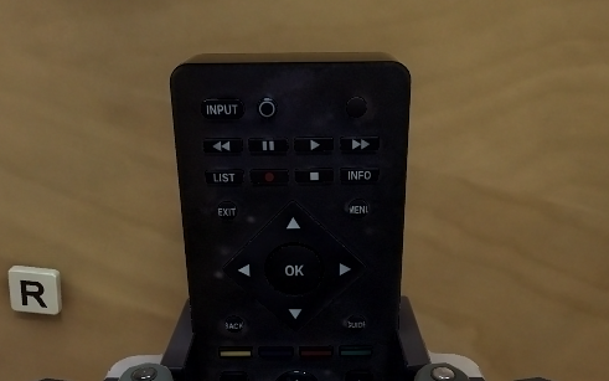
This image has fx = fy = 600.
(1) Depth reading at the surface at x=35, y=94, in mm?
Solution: 210
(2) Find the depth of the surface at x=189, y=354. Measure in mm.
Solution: 145
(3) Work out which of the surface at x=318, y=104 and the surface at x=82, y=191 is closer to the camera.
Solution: surface at x=318, y=104
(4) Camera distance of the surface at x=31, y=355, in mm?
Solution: 246
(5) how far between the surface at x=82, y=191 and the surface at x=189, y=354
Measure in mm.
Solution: 101
